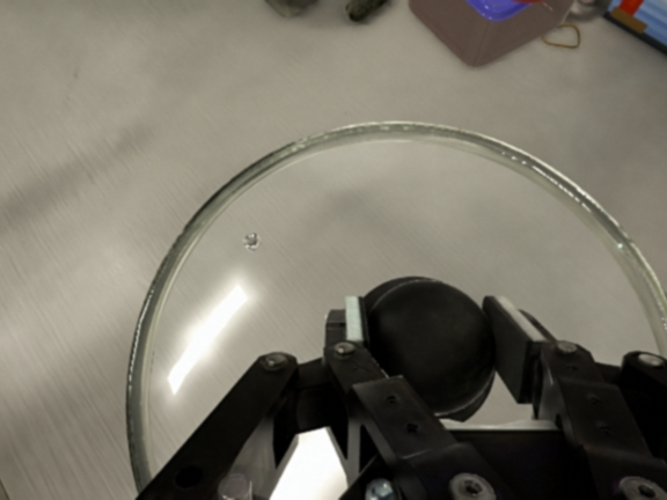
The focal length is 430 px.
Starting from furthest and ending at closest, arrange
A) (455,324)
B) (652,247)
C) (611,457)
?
1. (652,247)
2. (455,324)
3. (611,457)

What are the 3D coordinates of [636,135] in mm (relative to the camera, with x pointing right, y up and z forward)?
(300, 113, 423)

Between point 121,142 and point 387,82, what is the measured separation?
0.281 meters

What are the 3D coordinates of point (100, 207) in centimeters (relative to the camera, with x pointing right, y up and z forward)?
(-21.9, 4.0, 40.1)

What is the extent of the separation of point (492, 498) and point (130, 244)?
0.387m

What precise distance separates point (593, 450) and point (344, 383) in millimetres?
51

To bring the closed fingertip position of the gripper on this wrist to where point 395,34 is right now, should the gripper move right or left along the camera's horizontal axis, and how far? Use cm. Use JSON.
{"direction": "right", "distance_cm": 3.6}

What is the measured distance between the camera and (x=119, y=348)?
1.152 feet

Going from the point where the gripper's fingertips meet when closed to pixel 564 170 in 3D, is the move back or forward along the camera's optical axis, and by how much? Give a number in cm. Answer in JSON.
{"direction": "forward", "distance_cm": 24.4}

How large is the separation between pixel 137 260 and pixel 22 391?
133 millimetres

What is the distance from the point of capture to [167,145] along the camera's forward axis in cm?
42.7

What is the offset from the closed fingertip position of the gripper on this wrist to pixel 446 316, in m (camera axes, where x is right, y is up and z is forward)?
(0.005, 0.004, -0.022)

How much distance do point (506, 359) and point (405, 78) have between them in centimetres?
38.5

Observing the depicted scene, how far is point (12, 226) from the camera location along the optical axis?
1.296 ft

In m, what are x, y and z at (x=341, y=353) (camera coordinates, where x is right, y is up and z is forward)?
(0.002, -0.028, 0.116)

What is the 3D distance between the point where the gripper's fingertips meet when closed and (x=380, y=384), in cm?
7.5

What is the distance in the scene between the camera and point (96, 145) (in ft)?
1.405

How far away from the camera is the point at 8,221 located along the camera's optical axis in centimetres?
39.7

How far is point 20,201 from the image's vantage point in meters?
0.405

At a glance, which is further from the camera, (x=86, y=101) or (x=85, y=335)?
(x=86, y=101)

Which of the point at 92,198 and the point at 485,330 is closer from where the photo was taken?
the point at 485,330

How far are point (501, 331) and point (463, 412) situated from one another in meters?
0.037

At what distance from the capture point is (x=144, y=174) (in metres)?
0.414

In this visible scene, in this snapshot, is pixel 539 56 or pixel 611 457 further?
pixel 539 56

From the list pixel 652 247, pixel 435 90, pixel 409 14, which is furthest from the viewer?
pixel 409 14

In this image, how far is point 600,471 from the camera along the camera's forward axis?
0.068 m

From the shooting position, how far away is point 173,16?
0.495m
